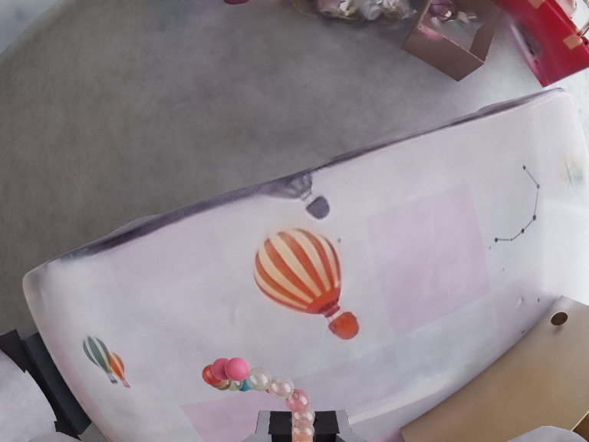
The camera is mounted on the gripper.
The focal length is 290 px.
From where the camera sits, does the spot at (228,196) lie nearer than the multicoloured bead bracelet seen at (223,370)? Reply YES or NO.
NO
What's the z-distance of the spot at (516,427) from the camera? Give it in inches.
5.6
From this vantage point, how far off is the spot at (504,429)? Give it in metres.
0.148
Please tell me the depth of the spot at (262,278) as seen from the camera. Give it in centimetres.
21.2
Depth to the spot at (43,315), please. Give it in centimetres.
20.5
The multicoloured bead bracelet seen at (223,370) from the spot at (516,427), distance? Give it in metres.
0.234
